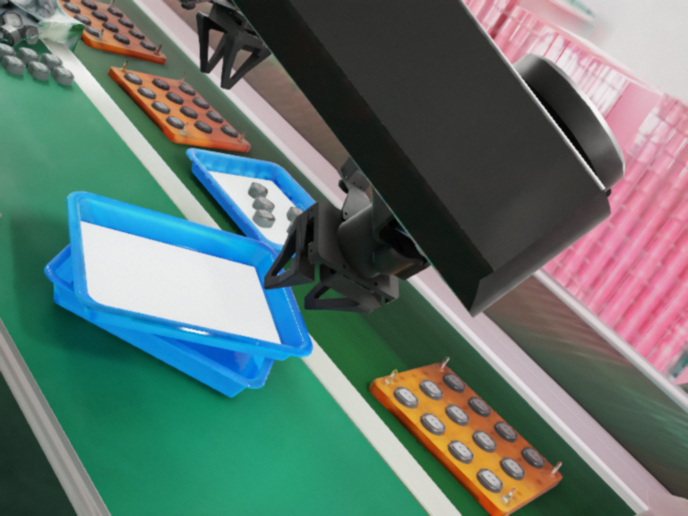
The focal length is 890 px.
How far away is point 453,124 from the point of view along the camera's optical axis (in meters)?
0.41

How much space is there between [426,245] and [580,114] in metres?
0.09

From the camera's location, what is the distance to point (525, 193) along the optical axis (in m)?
0.41

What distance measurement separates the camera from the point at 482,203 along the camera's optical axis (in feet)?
1.35

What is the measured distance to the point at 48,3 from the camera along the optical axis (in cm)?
124.2

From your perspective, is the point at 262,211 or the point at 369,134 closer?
the point at 369,134

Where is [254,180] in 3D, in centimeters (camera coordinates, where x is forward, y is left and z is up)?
(124.7, 12.5, 10.9)

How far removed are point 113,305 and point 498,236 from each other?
42.8cm

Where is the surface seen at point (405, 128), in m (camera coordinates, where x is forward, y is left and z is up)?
(0.412, -0.028, 0.060)

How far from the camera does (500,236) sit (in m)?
0.41

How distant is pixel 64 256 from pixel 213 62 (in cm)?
51.3

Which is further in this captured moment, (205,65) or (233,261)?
(205,65)

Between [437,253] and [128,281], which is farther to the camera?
[128,281]

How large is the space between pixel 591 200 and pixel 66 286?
0.48m

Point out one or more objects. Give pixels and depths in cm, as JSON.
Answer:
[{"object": "blue tray", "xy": [203, 243], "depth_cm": 88.6}, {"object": "grey component", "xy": [513, 469], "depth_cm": 91.1}]

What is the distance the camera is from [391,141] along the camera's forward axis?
41.4 centimetres

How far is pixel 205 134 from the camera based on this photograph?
1274mm

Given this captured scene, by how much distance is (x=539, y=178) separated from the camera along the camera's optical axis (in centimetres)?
40.9
